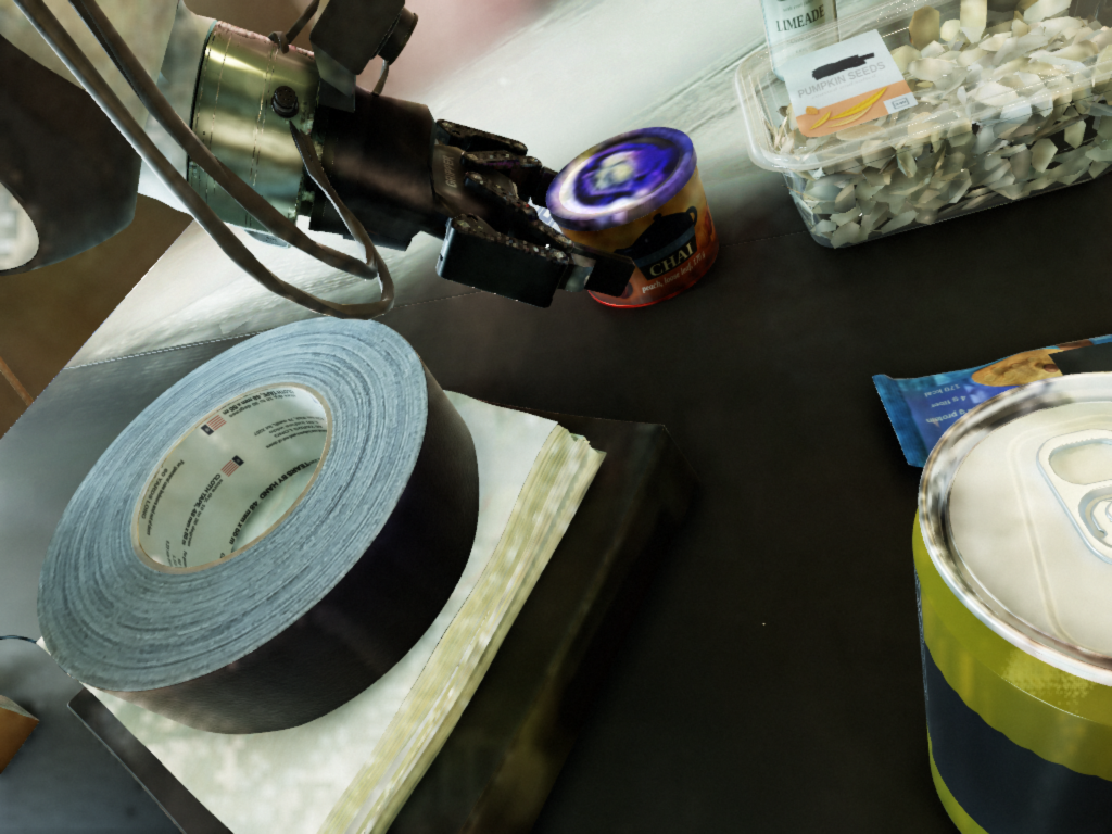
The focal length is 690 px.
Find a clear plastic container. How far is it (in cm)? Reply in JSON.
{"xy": [910, 187], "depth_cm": 33.4}
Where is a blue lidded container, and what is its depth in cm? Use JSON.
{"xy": [589, 193], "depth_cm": 38.8}
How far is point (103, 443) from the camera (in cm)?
56.8
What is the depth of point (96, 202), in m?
0.209
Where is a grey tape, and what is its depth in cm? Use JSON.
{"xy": [358, 571], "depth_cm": 20.3}
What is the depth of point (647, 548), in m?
0.282
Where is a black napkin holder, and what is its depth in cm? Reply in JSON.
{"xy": [507, 747], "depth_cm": 23.1}
